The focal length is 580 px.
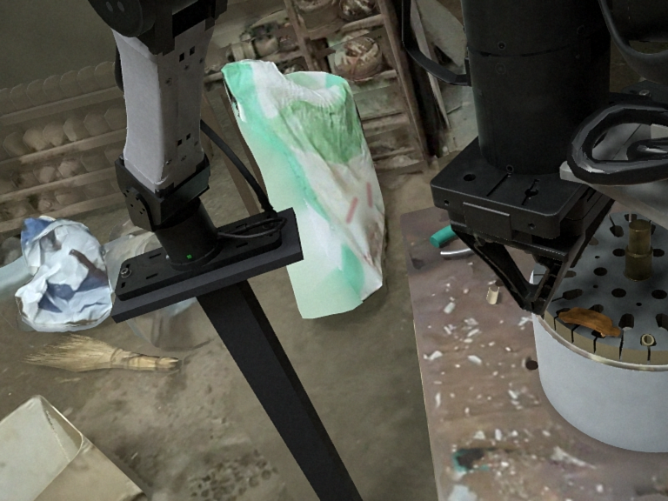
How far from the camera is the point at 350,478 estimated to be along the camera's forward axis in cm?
100.2

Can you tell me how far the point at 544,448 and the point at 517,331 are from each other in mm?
107

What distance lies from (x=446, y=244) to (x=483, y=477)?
252 mm

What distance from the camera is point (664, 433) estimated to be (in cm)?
35.5

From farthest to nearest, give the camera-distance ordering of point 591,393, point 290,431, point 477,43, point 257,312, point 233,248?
point 290,431 > point 257,312 > point 233,248 > point 591,393 > point 477,43

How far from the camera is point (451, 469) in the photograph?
40.1 cm

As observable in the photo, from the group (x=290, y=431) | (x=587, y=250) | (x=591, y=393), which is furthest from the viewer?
(x=290, y=431)

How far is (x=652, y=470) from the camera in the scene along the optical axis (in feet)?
1.188

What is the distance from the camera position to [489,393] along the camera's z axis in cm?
43.9

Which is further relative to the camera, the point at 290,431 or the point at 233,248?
the point at 290,431

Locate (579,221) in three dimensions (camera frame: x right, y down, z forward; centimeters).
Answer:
(10.8, -1.3, 25.4)

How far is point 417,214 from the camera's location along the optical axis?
25.17 inches

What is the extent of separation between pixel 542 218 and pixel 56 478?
113.0cm

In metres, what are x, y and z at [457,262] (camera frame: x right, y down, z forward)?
(0.121, 0.011, 0.561)

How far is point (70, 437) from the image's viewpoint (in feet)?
4.505

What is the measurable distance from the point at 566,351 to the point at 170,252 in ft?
1.433

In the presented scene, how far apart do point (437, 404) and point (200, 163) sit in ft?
1.040

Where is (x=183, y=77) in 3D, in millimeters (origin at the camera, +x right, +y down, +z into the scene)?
(-113, -129, 432)

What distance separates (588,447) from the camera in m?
0.385

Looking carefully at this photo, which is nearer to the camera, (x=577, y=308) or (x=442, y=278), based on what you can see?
(x=577, y=308)

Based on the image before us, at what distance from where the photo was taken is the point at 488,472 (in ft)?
1.286

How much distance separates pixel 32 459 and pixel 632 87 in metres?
1.394
